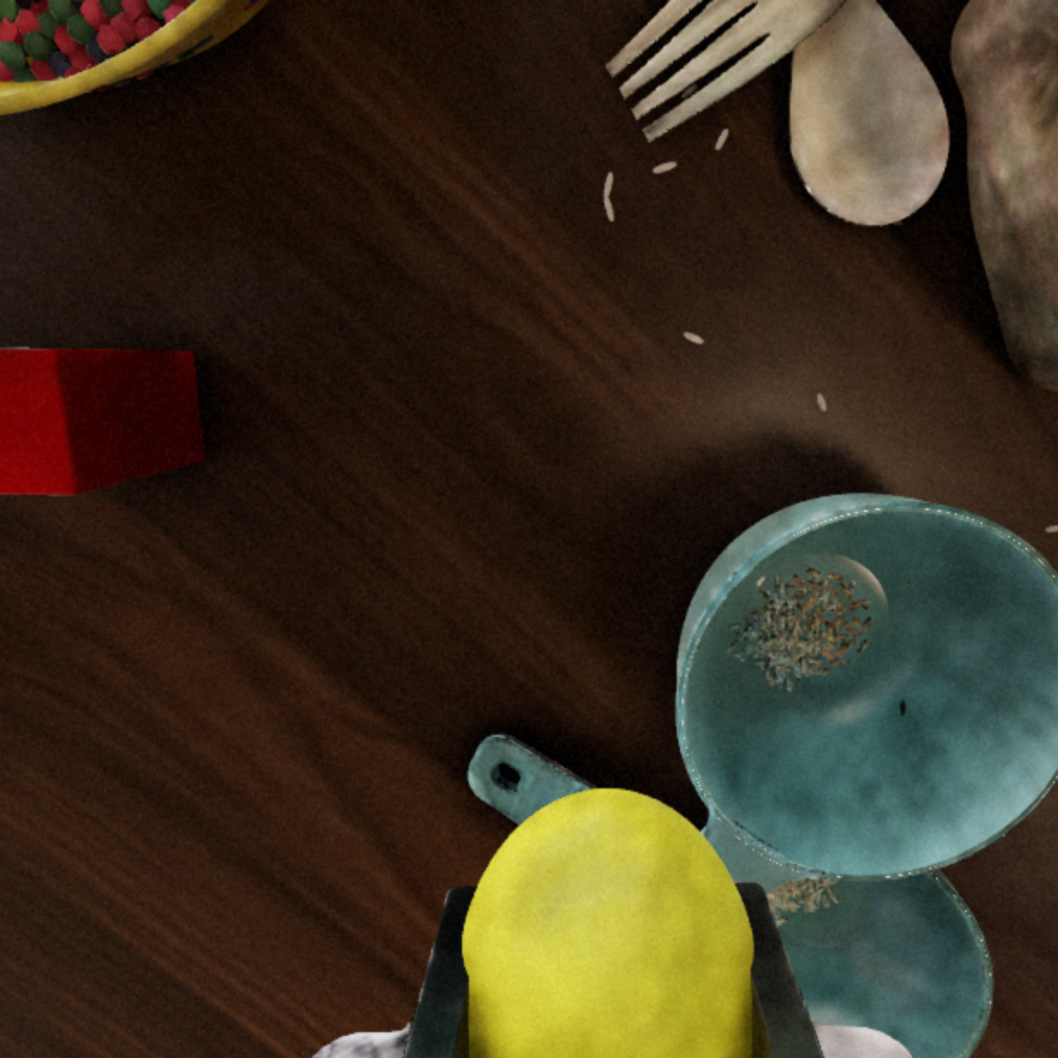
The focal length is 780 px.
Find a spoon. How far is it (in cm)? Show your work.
Pixel: (861, 102)
Edge pixels: (797, 169), (927, 71)
Size in the image = √((927 - 797)² + (169 - 71)²) = 163 px
True size ≈ 3.7 cm
Distance from the camera = focal length · true size / size in the image = 780 · 3.7 / 163 = 17.7 cm
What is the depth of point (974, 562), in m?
0.197
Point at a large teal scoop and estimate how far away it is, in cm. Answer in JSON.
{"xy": [897, 744], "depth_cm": 21.7}
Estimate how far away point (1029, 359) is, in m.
0.196
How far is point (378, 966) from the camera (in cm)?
25.7
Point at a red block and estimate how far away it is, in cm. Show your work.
Pixel: (93, 431)
Edge pixels: (56, 349), (56, 494)
Size in the image = 494 - 349 = 145 px
True size ≈ 2.9 cm
Distance from the camera = focal length · true size / size in the image = 780 · 2.9 / 145 = 15.6 cm
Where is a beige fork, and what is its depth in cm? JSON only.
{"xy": [773, 19], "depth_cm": 17.8}
